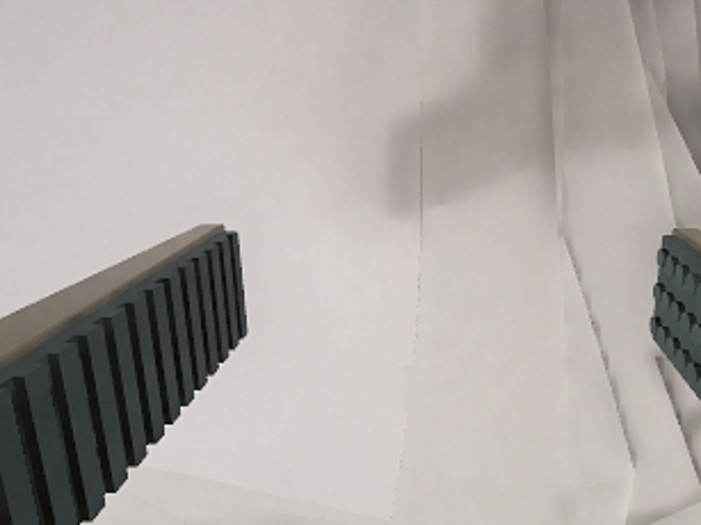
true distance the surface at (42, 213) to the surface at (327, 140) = 0.088m
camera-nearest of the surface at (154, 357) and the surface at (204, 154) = the surface at (154, 357)
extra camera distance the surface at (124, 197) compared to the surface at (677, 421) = 0.039m
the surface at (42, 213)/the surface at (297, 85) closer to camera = the surface at (297, 85)
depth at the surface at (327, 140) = 0.133m
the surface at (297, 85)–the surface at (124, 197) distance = 0.060m
